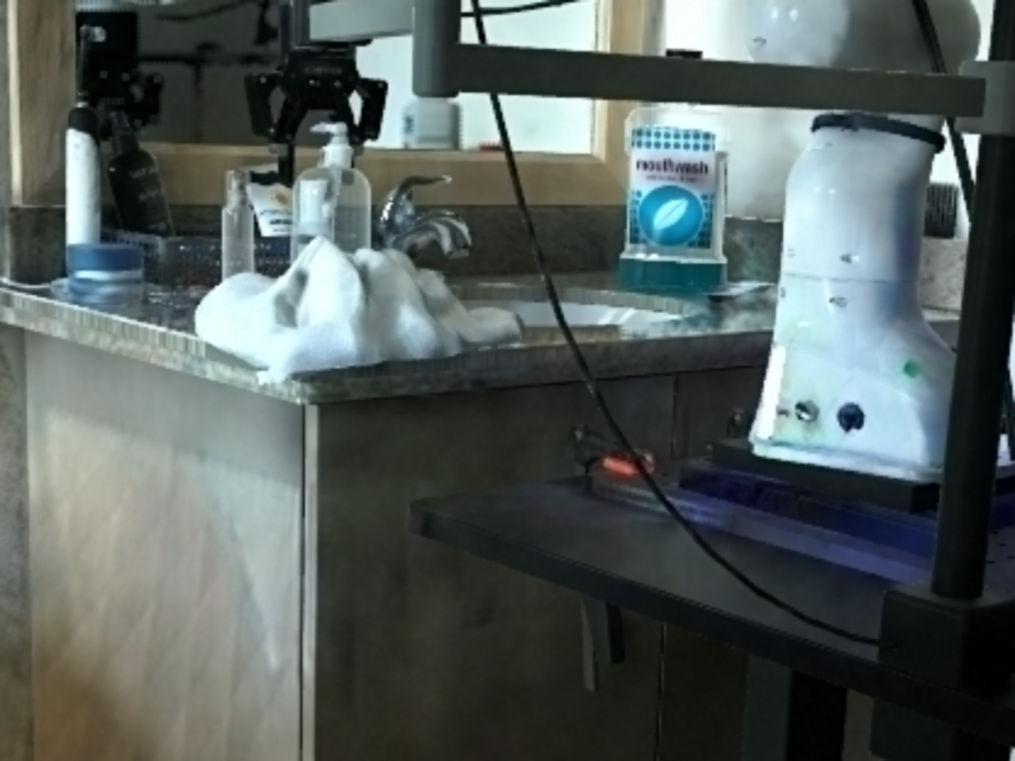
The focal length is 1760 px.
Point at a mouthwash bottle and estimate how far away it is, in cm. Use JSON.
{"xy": [684, 203], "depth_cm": 200.6}
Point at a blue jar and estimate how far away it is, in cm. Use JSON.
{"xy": [118, 262], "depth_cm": 166.1}
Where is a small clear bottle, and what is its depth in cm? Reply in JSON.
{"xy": [235, 262], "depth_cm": 170.1}
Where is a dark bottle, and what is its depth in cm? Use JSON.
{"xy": [137, 193], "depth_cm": 177.9}
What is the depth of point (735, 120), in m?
2.206
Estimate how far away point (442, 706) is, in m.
1.547
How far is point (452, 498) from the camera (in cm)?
141.0
